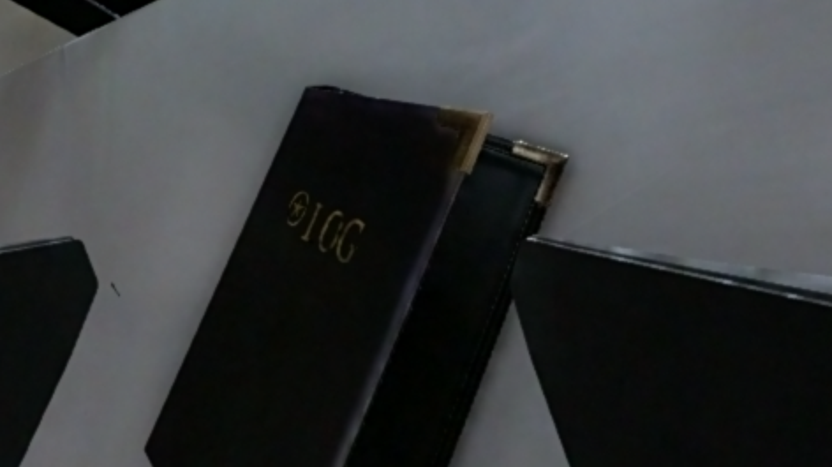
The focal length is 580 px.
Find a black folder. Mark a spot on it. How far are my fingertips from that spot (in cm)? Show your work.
Where the fingertips would meet: pixel (302, 260), depth ≈ 9.4 cm
Black folder: pixel (311, 450), depth ≈ 23.0 cm
Forward = object depth − fingertip depth = 23.0 − 9.4 = 13.6 cm
Right of the fingertips ≈ -0.5 cm
Down from the fingertips ≈ 10.0 cm
Total distance = √(forward² + right² + down²) = √(13.6² + (-0.5)² + 10.0²) = 16.9 cm
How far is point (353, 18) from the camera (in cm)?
36.8
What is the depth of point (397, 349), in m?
0.293
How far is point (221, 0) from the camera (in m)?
0.426
